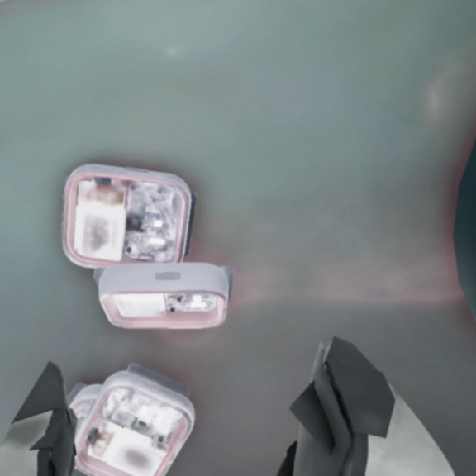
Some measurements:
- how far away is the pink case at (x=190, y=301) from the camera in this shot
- 17.8 centimetres
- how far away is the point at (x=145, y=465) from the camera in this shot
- 19.1 centimetres
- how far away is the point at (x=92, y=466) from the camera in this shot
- 18.9 centimetres
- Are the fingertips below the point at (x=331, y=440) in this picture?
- No
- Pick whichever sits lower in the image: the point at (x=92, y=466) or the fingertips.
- The point at (x=92, y=466)
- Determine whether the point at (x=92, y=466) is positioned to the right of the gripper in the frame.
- No
